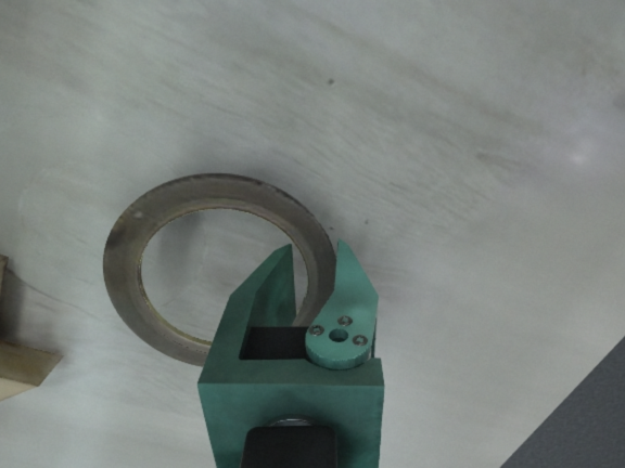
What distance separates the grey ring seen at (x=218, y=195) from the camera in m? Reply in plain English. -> Looks like 0.160 m.
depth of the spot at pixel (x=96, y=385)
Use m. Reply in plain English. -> I'd say 0.251 m.
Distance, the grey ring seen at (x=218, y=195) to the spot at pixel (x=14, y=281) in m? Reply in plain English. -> Around 0.139 m, point to point.
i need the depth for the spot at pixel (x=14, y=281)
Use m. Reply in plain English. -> It's 0.216 m away.
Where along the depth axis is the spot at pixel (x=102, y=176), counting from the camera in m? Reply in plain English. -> Approximately 0.189 m.
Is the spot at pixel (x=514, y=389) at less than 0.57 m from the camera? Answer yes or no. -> Yes.
